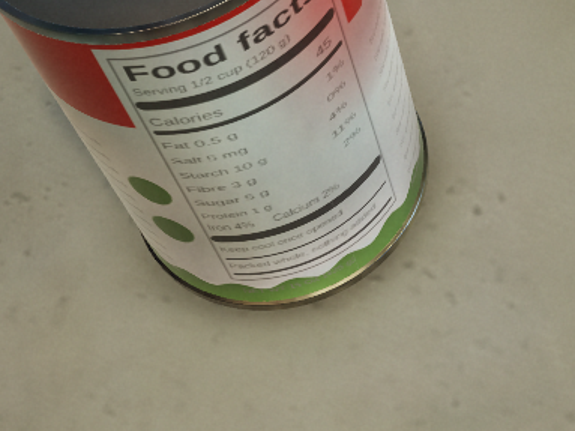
Operator: How far do you reckon the spot at column 185, row 174 is from the food can near column 284, row 74 (millimeters)? Reply in plain English.
Robot: The spot at column 185, row 174 and the food can near column 284, row 74 are 34 millimetres apart.
Operator: How far do you reckon the spot at column 264, row 201 is from the spot at column 385, row 144 (millimeters)? Reply in plain English.
Robot: The spot at column 264, row 201 and the spot at column 385, row 144 are 33 millimetres apart.
Operator: How far do you reckon the spot at column 407, row 218 is from the spot at column 419, row 129 (millimeters)? Reply in plain English.
Robot: The spot at column 407, row 218 and the spot at column 419, row 129 are 23 millimetres apart.
Operator: How far do you reckon the spot at column 137, row 146 is from the spot at column 260, row 111 (millimeters)? Reply in plain English.
Robot: The spot at column 137, row 146 and the spot at column 260, row 111 are 27 millimetres apart.
Operator: Judge whether the food can near column 284, row 74 lies more than 200 millimetres away from the camera. Return a boolean.
Robot: true
